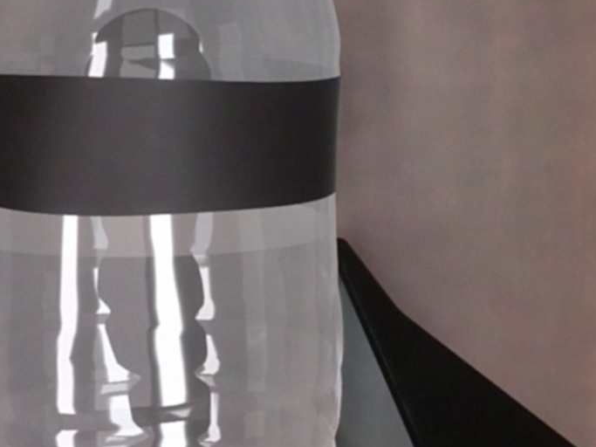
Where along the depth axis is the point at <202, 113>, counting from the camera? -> 14.0 centimeters.
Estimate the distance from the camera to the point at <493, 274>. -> 20.9 centimeters.
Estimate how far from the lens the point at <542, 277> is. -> 21.1 centimeters.
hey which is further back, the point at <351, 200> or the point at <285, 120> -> The point at <351, 200>.
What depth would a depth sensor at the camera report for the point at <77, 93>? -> 13.6 centimeters.
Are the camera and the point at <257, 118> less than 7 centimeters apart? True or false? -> False.
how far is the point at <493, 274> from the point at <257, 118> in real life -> 8.0 centimeters.
